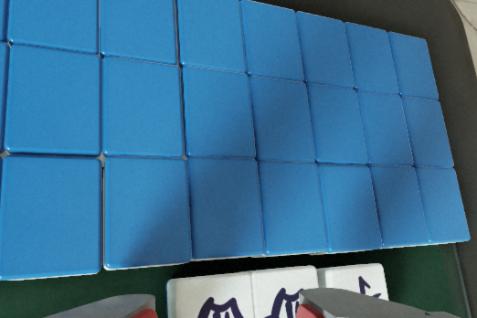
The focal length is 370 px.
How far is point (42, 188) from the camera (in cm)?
13.7
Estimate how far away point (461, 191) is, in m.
0.242
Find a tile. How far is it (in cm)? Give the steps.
Pixel: (142, 12)
Opposite edges: (99, 16), (175, 17)
Span in the image = sqrt((175 - 99)**2 + (17 - 16)**2) = 76 px
Real span ~ 3.4 cm
Distance = focal length * real span / span in the image = 370 * 3.4 / 76 = 16.6 cm
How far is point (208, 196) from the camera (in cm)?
16.1
